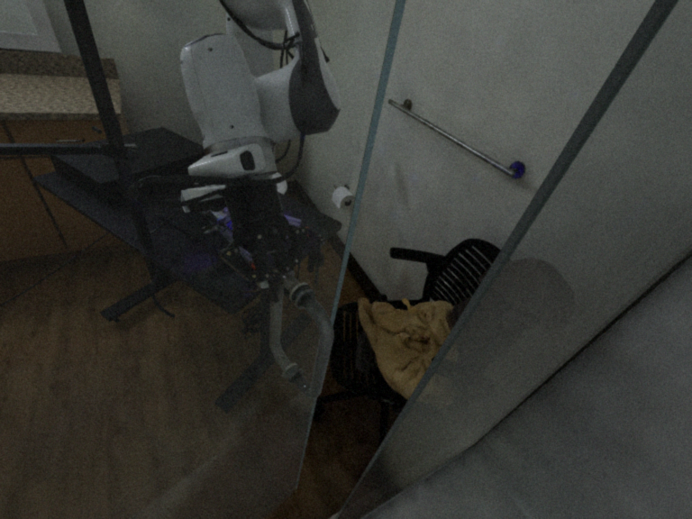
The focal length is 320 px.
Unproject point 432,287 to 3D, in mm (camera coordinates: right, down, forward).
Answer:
(347, 113, 1277)

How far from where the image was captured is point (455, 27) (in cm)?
112.0

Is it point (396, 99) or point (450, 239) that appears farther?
point (396, 99)

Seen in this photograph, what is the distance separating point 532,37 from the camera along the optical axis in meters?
0.909

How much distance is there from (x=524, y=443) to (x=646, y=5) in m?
1.347

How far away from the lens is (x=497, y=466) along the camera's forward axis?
53.07 inches

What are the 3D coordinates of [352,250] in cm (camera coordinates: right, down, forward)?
(4.5, -6.2, 211.0)

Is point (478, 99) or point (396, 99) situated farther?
point (396, 99)

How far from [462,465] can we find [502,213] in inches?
42.37

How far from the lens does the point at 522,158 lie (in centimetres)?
100.3

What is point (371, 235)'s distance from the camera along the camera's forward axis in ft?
6.134

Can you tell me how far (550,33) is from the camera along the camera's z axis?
2.848 feet

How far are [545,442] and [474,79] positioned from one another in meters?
1.290

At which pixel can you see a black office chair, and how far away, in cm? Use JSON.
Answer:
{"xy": [361, 388], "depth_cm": 103.7}

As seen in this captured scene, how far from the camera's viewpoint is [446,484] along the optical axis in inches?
51.50

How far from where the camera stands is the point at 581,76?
0.826 m

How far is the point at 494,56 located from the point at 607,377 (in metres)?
1.025

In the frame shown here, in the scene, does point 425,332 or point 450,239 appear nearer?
point 425,332
